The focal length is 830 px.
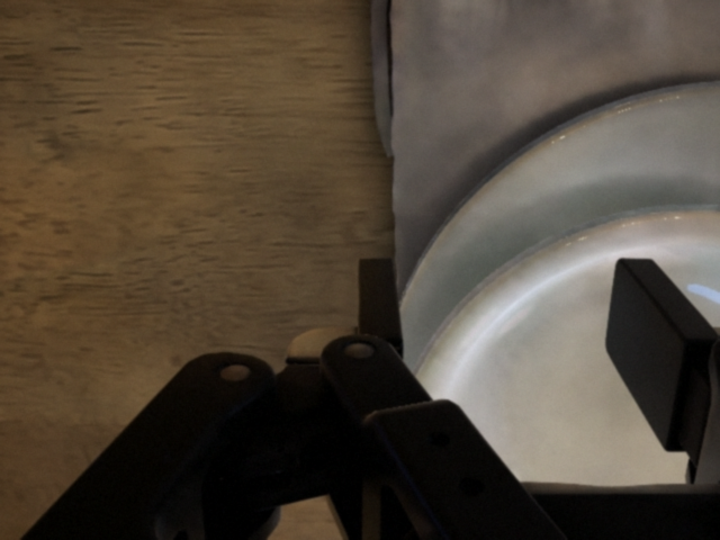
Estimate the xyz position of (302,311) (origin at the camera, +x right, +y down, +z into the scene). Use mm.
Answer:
(-18, 12, 250)

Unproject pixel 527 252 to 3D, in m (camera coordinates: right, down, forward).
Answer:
(0.040, -0.004, 0.195)

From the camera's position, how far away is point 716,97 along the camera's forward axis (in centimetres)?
20.3

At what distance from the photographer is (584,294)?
0.229 m

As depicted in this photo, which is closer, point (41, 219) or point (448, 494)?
point (448, 494)

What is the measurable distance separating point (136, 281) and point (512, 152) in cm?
11.6

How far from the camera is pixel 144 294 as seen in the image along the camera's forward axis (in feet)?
0.815

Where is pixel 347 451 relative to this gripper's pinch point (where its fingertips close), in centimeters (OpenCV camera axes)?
(-3.1, 2.2, -4.9)

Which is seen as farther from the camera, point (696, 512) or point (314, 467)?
point (314, 467)

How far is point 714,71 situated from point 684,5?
0.019 m

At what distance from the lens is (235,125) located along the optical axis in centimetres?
22.9

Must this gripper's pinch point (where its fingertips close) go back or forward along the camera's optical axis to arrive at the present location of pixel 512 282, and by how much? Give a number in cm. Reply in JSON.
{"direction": "forward", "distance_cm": 2.2}

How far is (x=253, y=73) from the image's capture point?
224 millimetres

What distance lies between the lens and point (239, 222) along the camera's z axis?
240mm

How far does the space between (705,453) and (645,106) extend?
0.109 meters

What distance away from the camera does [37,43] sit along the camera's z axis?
221 mm

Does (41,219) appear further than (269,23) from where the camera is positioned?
Yes

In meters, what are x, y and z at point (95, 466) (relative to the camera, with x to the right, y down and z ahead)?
(-0.031, 0.023, 0.098)

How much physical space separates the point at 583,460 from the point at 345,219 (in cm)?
10.2

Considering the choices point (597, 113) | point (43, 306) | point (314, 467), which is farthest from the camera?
point (43, 306)

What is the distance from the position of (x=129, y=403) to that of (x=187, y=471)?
0.569ft

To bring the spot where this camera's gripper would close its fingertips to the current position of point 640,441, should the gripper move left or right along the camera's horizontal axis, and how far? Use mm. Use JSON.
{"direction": "right", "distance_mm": 54}

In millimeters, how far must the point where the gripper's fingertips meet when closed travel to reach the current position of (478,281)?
57

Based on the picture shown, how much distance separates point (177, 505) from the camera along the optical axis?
0.097 metres

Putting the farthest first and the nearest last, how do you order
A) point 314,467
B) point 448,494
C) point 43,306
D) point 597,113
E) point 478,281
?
1. point 43,306
2. point 478,281
3. point 597,113
4. point 314,467
5. point 448,494

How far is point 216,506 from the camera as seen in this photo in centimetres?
12.2

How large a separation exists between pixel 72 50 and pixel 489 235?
12.2 centimetres
